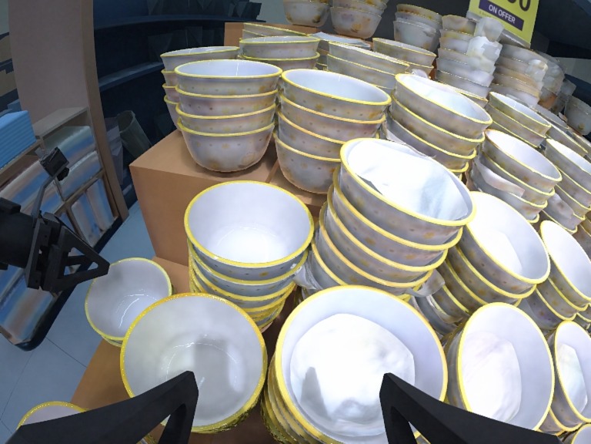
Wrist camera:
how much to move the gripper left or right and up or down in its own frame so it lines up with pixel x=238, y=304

5.2 centimetres to the left, 3.5 centimetres down

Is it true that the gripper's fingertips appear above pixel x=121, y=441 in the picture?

yes

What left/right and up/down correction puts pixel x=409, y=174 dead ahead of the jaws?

11.4 centimetres to the right, 8.8 centimetres up

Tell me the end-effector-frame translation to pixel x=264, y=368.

2.0 centimetres to the left, 5.3 centimetres down, 7.5 centimetres forward

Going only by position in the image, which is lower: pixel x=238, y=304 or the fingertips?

the fingertips

